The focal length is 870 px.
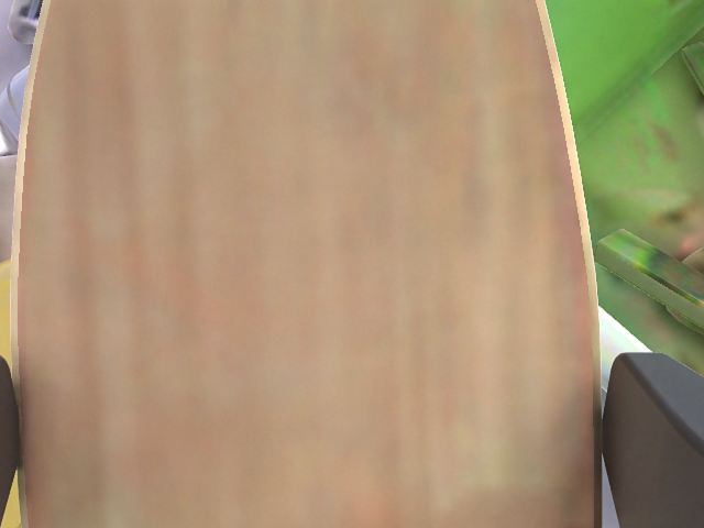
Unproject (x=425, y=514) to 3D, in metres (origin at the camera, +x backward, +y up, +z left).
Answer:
(-0.079, -0.023, -0.007)

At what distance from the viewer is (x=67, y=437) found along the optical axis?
7.9cm

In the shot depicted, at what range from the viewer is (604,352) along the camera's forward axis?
16.3 cm

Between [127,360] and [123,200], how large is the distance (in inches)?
0.57

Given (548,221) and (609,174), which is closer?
(548,221)

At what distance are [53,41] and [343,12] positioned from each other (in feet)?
0.085

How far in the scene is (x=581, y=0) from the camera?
297mm

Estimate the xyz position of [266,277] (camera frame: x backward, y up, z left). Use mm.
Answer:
(-79, -1, 8)

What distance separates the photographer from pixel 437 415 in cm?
7.9

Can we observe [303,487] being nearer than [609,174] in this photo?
Yes

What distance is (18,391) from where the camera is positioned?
7.9 centimetres

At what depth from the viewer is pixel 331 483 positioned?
0.079 metres

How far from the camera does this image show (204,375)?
79 mm

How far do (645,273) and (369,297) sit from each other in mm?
207

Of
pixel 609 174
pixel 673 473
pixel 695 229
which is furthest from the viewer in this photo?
pixel 609 174

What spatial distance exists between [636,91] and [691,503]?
0.950ft

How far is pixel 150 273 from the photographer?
3.12 inches
